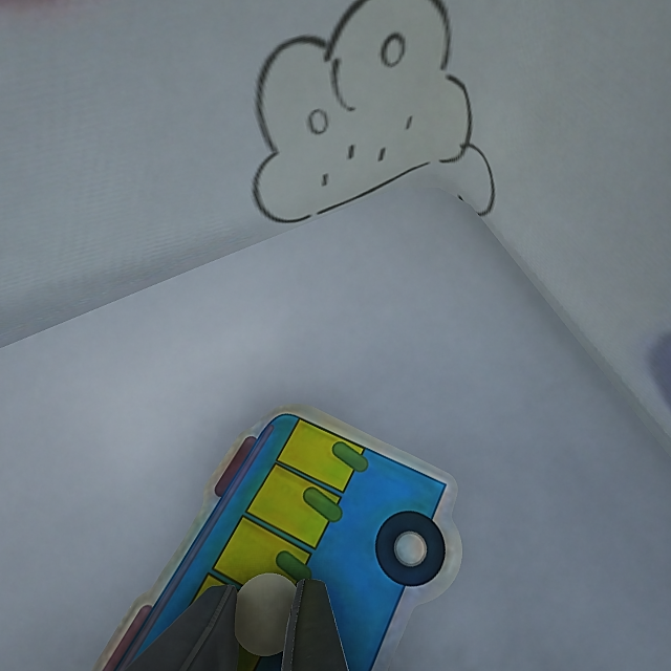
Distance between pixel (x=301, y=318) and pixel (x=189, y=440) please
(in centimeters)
7 centimeters.
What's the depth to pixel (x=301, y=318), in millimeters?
203 millimeters.
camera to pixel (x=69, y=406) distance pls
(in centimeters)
19 centimeters.
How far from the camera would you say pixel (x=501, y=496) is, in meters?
0.17 meters.
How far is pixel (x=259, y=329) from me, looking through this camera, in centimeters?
20 centimeters.
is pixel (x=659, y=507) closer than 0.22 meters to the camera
Yep.
